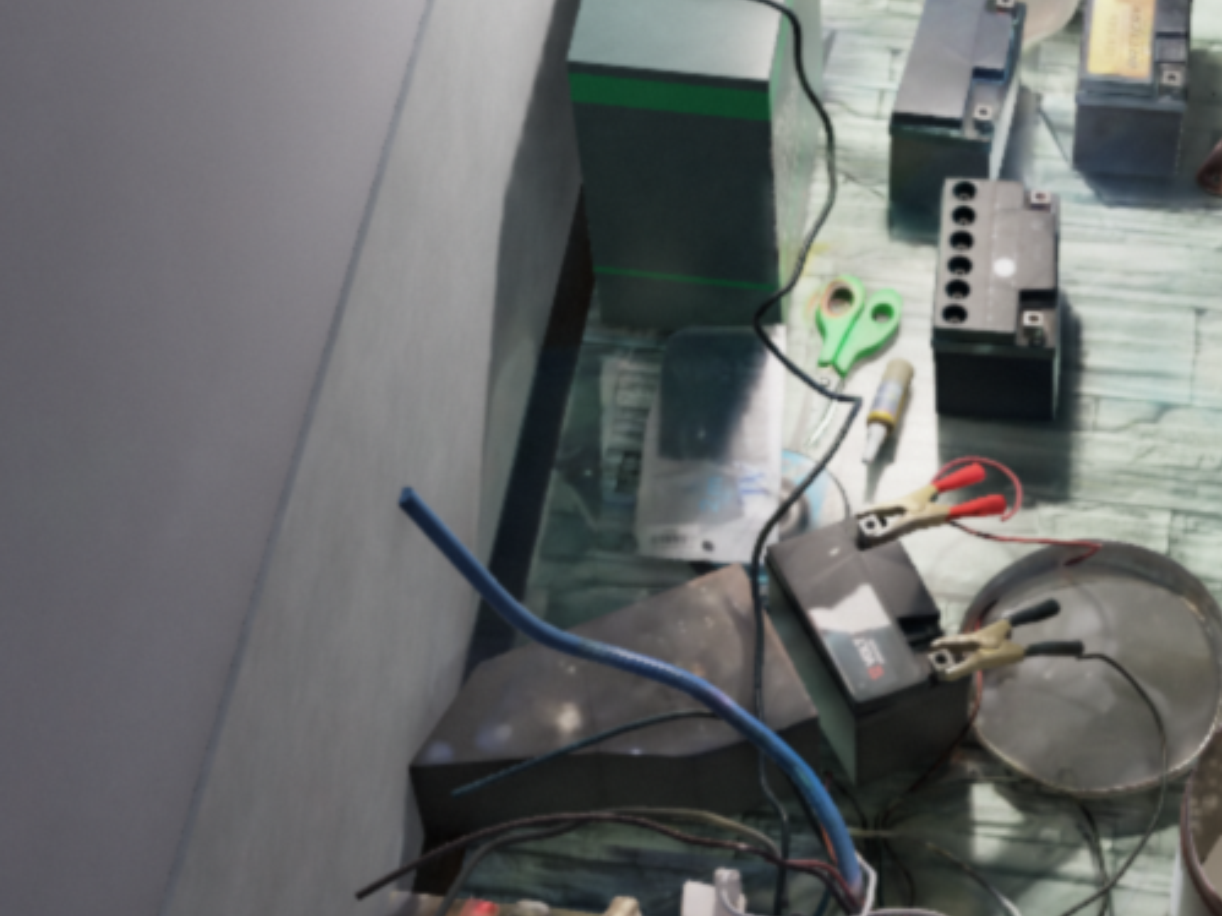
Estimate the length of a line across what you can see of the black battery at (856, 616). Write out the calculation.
True size ≈ 14.1 cm
Edges: (814, 529), (924, 758)
Size in the image = √((924 − 814)² + (758 − 529)²) = 254 px
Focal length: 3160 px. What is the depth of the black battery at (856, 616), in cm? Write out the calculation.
Depth = focal length × true size / size in the image = 3160 × 14.1 / 254 = 175.4 cm
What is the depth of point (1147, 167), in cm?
200.8
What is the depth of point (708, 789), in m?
1.694
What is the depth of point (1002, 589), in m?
1.813
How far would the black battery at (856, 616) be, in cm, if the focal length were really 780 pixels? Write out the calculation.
Depth = focal length × true size / size in the image = 780 × 14.1 / 254 = 43.3 cm
